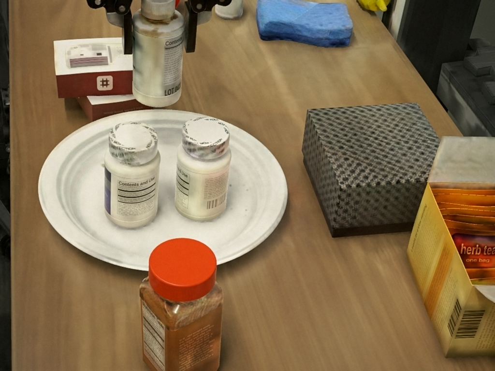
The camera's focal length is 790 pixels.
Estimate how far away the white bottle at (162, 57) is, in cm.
64.8
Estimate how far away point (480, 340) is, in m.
0.58
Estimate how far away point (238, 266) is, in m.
0.65
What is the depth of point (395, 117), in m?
0.72
